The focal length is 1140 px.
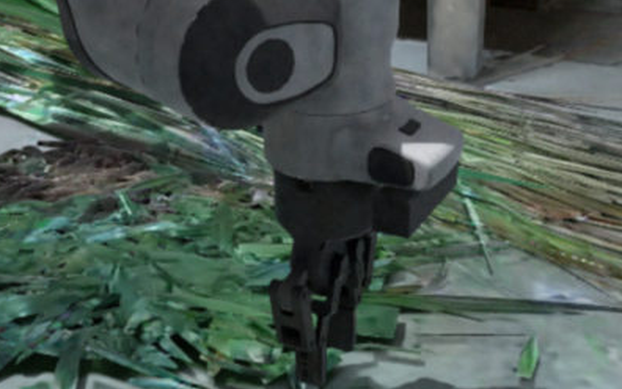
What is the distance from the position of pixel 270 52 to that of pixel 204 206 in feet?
1.770

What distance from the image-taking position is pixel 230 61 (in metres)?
0.634

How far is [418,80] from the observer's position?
5.065 feet

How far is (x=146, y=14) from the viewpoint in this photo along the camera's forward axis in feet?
2.164

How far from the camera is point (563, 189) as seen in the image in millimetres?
1247

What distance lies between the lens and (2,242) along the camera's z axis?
1083 mm

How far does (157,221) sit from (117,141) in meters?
0.277

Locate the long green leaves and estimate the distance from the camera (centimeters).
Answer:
(88,87), 149.1 centimeters

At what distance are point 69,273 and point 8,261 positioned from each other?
0.073 meters

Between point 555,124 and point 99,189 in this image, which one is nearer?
point 99,189

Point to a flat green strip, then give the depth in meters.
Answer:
[526,356], 0.966 meters

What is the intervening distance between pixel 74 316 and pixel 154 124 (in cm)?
47.4

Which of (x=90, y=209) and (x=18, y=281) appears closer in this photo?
(x=18, y=281)

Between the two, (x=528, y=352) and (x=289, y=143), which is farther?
(x=528, y=352)

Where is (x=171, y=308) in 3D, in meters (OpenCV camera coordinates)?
(-0.120, 0.098, 0.972)

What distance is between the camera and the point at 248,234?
111.3 cm

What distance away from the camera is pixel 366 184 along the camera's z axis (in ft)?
2.486

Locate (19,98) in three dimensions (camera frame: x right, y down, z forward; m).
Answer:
(-0.389, -0.130, 1.505)

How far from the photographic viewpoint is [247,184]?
1278 millimetres
